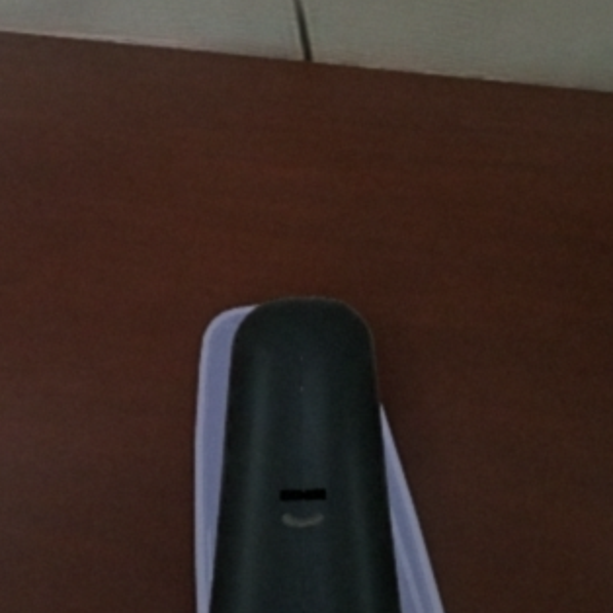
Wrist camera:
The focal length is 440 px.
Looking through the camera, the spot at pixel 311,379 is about 10.8 centimetres away.
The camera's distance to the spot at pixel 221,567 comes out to 8.7 centimetres.
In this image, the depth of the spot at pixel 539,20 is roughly 24.5 centimetres.
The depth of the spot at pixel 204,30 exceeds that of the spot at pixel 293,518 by 20.8 centimetres.
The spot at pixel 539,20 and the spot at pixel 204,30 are 18.8 centimetres apart.
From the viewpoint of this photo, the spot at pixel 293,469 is 9.5 centimetres away.
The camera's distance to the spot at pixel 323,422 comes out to 10.1 centimetres.
